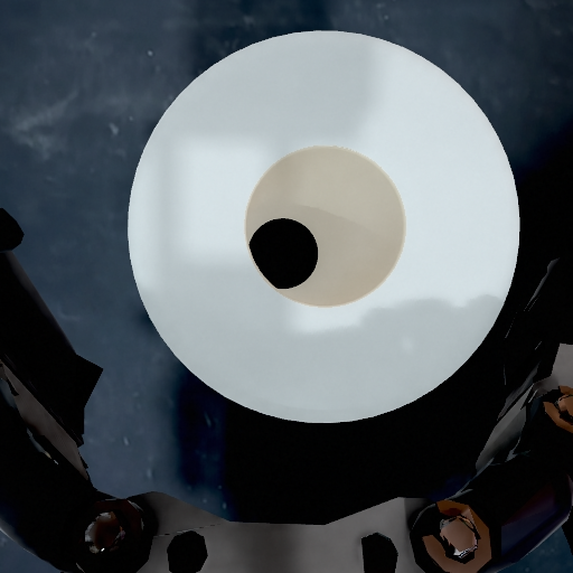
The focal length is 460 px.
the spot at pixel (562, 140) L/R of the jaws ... right
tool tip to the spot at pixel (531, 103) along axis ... 14.5 cm
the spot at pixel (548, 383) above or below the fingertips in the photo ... below
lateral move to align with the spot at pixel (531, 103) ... right by 13.3 cm
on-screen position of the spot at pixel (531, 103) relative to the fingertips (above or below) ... above
